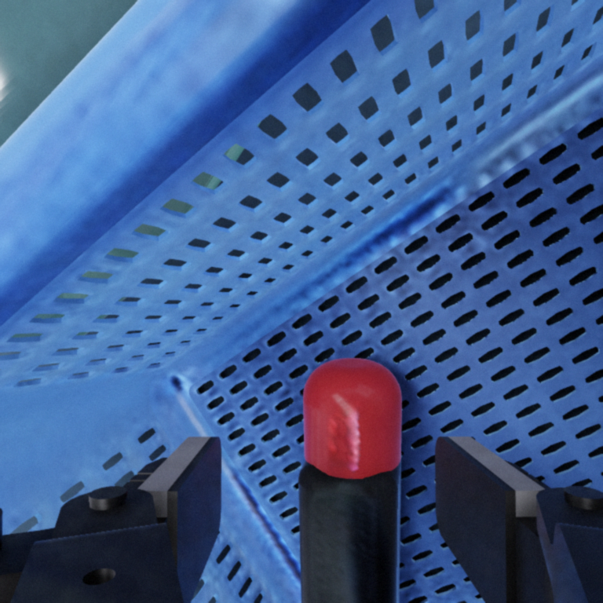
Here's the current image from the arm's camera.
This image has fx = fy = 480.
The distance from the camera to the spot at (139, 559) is forty-two millimetres.
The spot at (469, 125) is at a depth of one hundred twenty-four millimetres.
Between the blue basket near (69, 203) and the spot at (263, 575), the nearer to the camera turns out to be the blue basket near (69, 203).
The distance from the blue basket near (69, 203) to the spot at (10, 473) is one hundred millimetres.
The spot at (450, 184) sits one hundred forty-nine millimetres from the camera.
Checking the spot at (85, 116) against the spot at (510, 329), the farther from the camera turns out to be the spot at (510, 329).
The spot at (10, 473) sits one hundred thirty-six millimetres from the camera.
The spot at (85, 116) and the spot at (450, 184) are one hundred twelve millimetres apart.
